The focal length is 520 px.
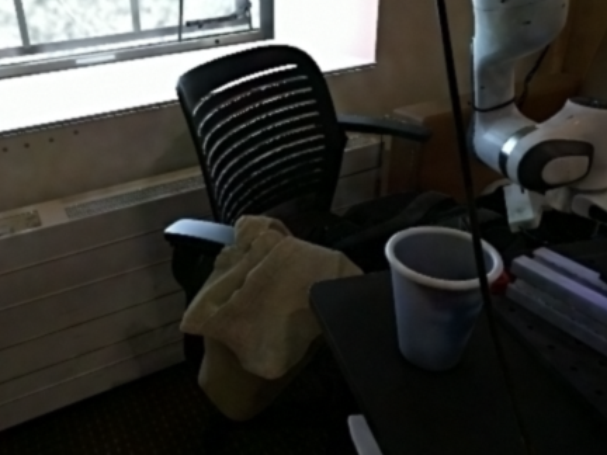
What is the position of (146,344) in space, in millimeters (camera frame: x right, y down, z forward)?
(-365, 270, 1181)

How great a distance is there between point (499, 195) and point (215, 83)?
730mm

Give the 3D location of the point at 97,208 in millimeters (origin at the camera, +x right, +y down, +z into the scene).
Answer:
(-414, -38, 993)

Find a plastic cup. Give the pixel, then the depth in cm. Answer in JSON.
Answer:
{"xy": [429, 294], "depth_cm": 42.4}

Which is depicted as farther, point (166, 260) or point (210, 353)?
point (166, 260)

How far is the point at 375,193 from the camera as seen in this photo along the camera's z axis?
1390mm

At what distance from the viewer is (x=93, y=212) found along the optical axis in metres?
0.975

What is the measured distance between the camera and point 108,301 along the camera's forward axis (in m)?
1.073

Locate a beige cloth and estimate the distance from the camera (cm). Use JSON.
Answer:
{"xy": [270, 287], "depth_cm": 64.7}

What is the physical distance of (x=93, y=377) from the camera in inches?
44.67

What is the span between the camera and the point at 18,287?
0.944m

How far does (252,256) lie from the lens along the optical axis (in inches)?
26.18

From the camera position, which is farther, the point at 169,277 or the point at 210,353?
the point at 169,277

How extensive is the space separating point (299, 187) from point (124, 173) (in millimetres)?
386

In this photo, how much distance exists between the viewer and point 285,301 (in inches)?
25.25

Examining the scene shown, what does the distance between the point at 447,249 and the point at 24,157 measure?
2.756 ft

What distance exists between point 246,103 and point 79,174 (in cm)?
39.4

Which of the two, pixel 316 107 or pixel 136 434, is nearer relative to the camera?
pixel 316 107

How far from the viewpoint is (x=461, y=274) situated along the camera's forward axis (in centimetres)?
48.4

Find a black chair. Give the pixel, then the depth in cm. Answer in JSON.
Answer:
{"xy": [197, 264], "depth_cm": 75.6}
